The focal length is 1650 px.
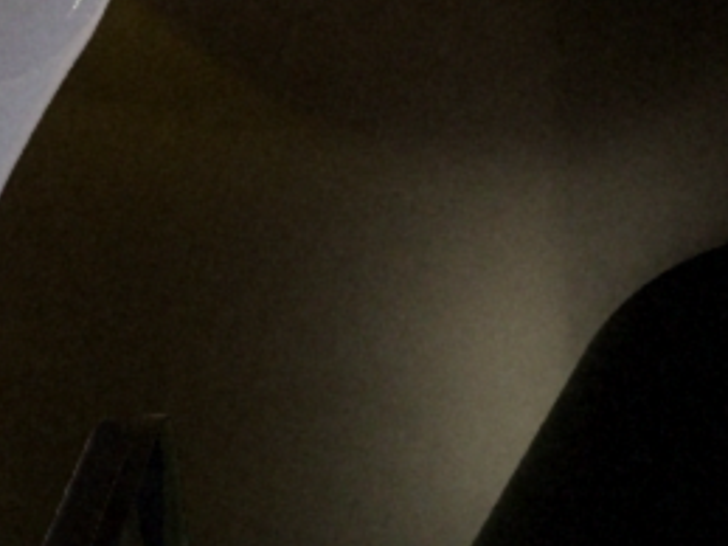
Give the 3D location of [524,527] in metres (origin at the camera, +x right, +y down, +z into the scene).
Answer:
(0.037, 0.059, 0.380)

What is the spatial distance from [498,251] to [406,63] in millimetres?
67

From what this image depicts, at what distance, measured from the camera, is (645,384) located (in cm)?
40.9

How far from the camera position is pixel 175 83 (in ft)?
1.59

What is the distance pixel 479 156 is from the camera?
47.3 centimetres

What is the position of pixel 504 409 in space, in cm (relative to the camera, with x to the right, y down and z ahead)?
(4.5, 4.4, 52.9)

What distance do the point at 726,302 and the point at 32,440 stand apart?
273mm

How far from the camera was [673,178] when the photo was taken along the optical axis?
460 mm

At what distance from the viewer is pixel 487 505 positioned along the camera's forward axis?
1.827ft

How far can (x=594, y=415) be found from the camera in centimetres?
41.2

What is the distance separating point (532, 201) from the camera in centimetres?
47.8

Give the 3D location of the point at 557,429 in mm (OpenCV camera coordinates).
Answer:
(51, 41, 427)

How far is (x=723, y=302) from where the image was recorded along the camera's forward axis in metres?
0.43

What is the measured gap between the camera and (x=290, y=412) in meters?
0.55

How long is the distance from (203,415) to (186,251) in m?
0.07

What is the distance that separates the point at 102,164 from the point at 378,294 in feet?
0.30

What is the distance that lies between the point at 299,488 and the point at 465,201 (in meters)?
0.14

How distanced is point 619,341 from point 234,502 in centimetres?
18.9
